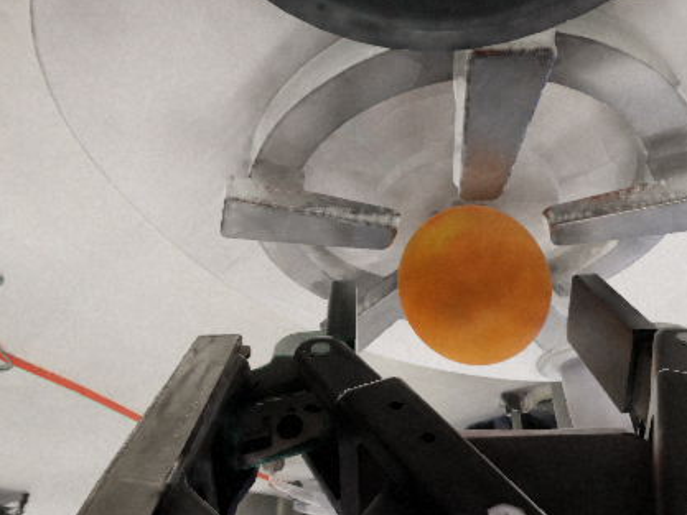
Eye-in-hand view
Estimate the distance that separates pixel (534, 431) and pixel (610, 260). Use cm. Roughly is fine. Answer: 11 cm.
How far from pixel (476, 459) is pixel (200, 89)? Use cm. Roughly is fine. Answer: 11 cm.
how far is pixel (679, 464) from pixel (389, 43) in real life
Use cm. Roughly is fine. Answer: 7 cm.
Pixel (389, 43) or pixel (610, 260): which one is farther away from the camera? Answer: Pixel (610, 260).
